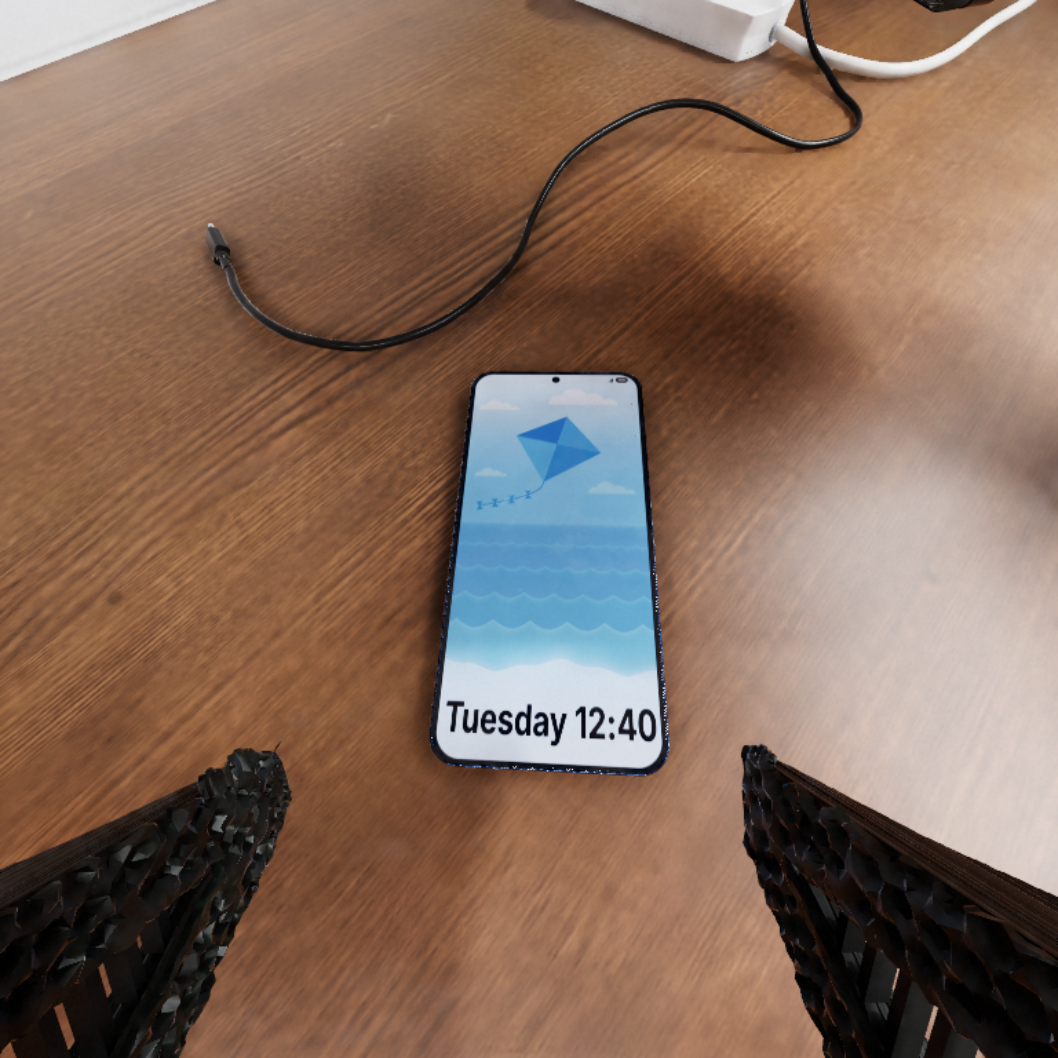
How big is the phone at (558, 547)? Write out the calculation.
True size: about 15.5 cm
Endpoints: (547, 771), (568, 372)
Size in the image = sqrt((568 - 547)^2 + (771 - 372)^2) = 400 px
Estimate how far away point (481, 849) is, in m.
0.134
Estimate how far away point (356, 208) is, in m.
0.259
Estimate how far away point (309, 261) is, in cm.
24.1
